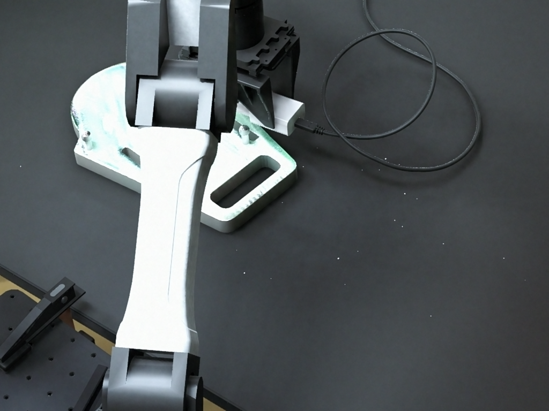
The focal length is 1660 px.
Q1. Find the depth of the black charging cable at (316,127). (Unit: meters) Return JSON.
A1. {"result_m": 1.78}

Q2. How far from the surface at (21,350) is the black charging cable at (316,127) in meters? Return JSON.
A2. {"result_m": 0.40}

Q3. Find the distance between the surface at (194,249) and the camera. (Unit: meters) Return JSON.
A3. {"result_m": 1.46}

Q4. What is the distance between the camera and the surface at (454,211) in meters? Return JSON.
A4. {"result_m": 1.78}

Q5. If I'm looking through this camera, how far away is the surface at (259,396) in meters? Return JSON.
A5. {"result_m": 1.63}

